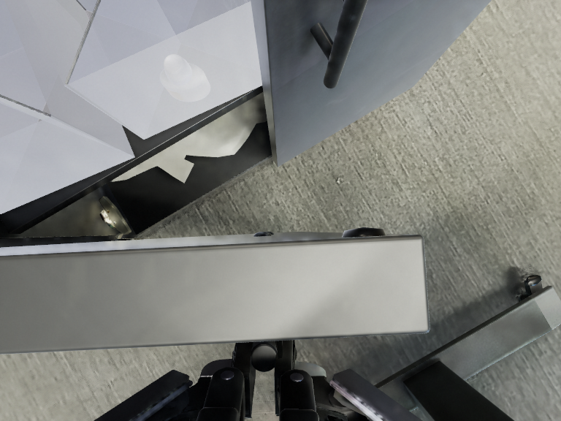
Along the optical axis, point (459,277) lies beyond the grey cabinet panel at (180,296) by 818 millimetres.
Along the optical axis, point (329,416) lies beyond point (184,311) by 63 millimetres.
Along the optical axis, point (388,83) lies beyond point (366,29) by 287 millimetres.
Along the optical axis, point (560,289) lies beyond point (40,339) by 818 millimetres.
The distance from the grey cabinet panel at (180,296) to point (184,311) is 3 millimetres.
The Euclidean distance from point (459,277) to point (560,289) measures 219 millimetres.
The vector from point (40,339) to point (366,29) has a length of 352 millimetres.
